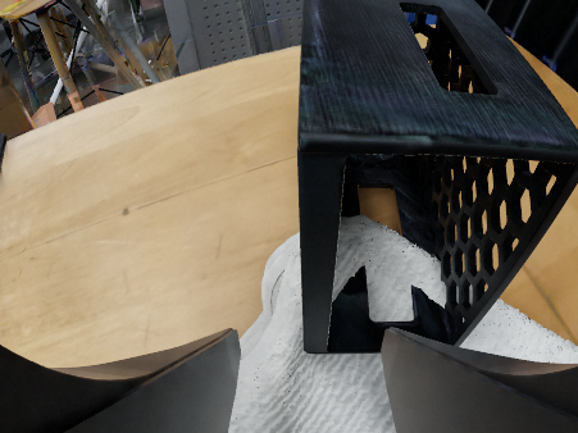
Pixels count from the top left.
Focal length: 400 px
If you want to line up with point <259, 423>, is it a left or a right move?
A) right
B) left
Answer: B) left
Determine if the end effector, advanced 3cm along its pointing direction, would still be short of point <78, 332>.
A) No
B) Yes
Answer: B) Yes
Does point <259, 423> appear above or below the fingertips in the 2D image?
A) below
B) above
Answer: A) below
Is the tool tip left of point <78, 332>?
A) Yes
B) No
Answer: B) No
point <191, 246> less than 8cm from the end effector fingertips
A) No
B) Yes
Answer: A) No
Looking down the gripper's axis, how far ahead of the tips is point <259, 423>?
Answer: 0.8cm.
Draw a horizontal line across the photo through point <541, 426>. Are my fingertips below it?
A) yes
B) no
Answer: B) no
